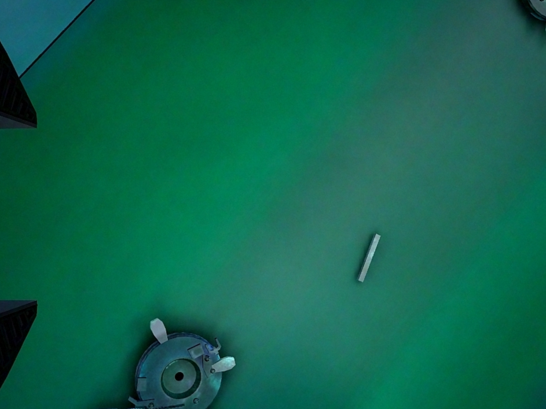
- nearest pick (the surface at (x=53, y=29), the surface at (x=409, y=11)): the surface at (x=53, y=29)
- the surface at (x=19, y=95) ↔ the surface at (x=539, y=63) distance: 30.9 cm
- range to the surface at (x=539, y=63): 39.8 cm
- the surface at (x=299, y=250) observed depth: 35.1 cm
